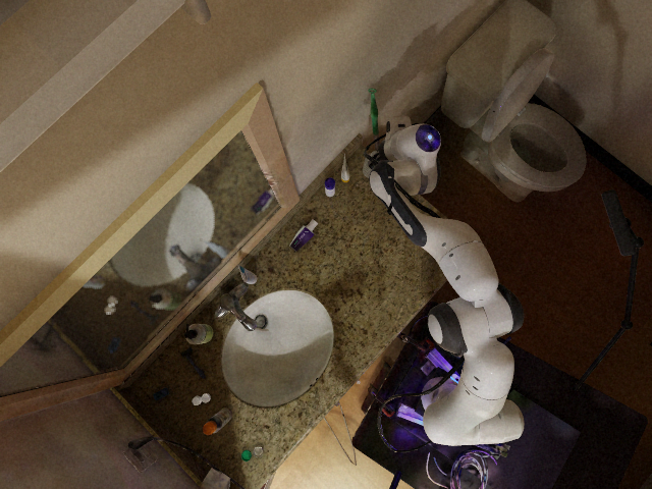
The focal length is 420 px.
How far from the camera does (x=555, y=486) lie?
4.760ft

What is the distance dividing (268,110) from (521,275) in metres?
1.95

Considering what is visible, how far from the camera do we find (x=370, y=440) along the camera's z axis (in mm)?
1495

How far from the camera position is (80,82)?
349mm

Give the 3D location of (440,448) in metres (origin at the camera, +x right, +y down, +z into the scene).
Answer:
(0.397, 0.707, 1.467)

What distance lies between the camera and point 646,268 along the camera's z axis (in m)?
2.30

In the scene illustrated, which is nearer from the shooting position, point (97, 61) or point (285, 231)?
point (97, 61)

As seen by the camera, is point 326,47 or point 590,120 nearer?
point 326,47

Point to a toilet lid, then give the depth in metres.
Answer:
(534, 74), 1.671 metres

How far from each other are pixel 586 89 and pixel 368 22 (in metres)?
1.72

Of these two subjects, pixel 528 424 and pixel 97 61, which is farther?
pixel 528 424

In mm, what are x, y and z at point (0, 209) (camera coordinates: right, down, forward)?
(-391, -42, 509)

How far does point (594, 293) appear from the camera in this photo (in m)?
2.29

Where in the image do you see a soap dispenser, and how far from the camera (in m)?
[207,332], 1.378 m

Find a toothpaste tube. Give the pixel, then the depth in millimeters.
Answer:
(302,238), 1495 millimeters

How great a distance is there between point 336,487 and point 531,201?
1.86 metres

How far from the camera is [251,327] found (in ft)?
4.58

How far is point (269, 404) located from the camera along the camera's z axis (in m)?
1.45

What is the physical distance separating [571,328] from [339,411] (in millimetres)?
1307

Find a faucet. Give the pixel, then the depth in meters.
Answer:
[221, 314], 1.453 meters

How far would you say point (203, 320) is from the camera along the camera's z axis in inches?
57.84
